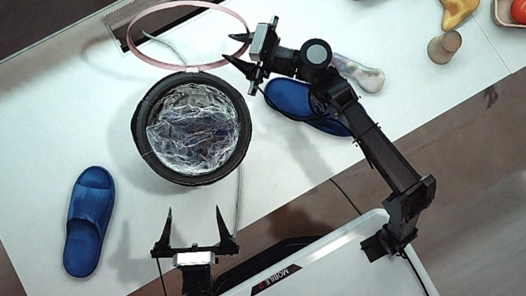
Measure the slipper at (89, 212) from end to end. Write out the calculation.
Actual span ≈ 27.8 cm
Endpoints: (77, 277), (99, 165)
Span in pixels = √((99 − 77)² + (277 − 165)²) = 114 px
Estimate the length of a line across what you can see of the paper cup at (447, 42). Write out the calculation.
Actual span ≈ 10.6 cm
Endpoints: (430, 60), (458, 32)
Span in pixels = √((458 − 430)² + (60 − 32)²) = 40 px
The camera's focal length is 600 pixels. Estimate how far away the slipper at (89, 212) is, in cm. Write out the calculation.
Depth = focal length × actual span / span in pixels = 600 × 27.8 / 114 = 146.3 cm
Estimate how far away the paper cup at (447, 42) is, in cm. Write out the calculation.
Depth = focal length × actual span / span in pixels = 600 × 10.6 / 40 = 159.0 cm
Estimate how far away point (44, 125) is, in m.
1.580
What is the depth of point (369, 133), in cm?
114.5
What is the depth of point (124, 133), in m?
1.577
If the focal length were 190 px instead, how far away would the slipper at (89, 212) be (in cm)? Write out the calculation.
Depth = focal length × actual span / span in pixels = 190 × 27.8 / 114 = 46.3 cm
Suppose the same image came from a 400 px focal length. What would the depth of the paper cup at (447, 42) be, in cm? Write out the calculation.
Depth = focal length × actual span / span in pixels = 400 × 10.6 / 40 = 106.0 cm
